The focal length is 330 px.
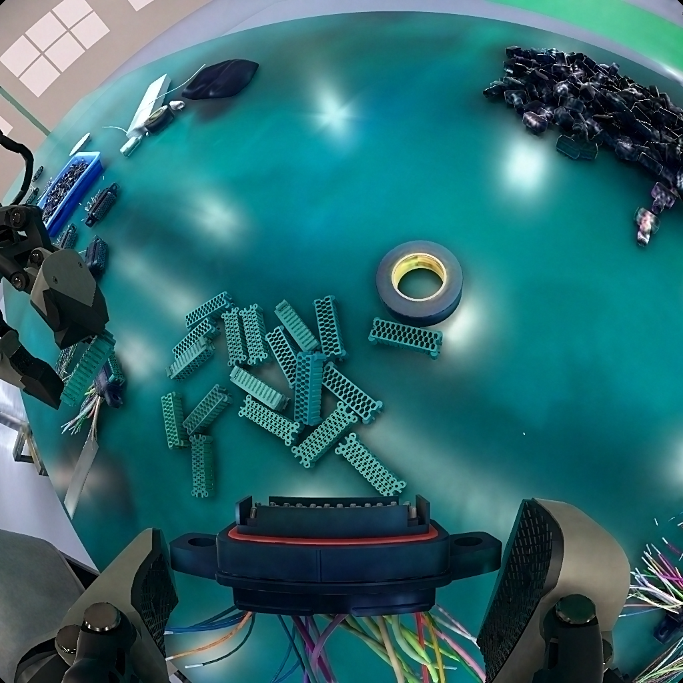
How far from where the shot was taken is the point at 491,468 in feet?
0.630

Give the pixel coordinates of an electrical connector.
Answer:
(347, 555)

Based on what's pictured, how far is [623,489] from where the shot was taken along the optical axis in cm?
15.5

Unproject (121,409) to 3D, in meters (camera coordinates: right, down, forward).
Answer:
(-0.238, 0.073, 0.298)

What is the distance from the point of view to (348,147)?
322 millimetres

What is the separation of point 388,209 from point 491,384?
0.174 m

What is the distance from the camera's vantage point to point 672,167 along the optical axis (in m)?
0.194

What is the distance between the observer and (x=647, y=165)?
0.639 ft

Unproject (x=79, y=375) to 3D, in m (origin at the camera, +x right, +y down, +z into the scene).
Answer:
(-0.150, 0.020, 0.148)

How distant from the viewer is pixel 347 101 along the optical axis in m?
0.356

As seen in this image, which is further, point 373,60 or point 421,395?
point 373,60

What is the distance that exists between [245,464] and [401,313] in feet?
0.541

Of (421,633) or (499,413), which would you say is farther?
(499,413)

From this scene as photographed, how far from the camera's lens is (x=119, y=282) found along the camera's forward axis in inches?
14.48

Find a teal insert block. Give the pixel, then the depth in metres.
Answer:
(202, 442), 0.243 metres

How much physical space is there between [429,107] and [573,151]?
0.573 feet

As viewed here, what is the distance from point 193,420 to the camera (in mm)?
253

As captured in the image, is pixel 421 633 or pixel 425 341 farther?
pixel 425 341

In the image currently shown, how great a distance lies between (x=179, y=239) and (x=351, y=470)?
32.1 cm
